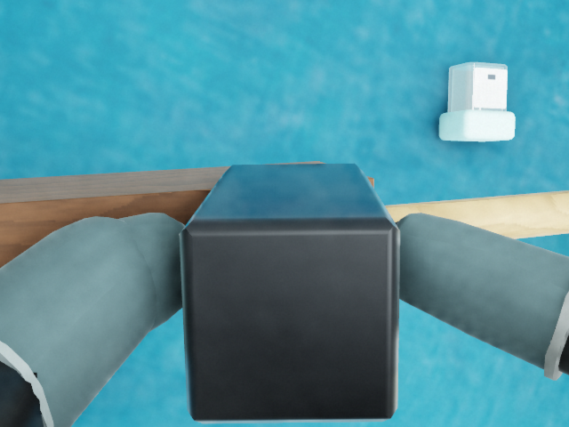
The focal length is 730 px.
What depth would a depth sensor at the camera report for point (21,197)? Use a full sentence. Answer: Seen from the camera, point (21,197) lies at a depth of 128 mm.
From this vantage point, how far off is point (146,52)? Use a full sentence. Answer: Point (146,52) sits 268 mm from the camera.
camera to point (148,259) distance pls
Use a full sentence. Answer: Measured from the camera, point (148,259) is 103 mm away.
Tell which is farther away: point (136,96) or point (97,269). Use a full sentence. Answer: Of point (136,96) and point (97,269), the one with the larger depth is point (136,96).
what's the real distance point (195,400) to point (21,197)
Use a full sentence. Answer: The vector from point (195,400) to point (21,197) has a length of 54 mm.
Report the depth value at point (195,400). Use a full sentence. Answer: In camera coordinates, point (195,400) has a depth of 95 mm.
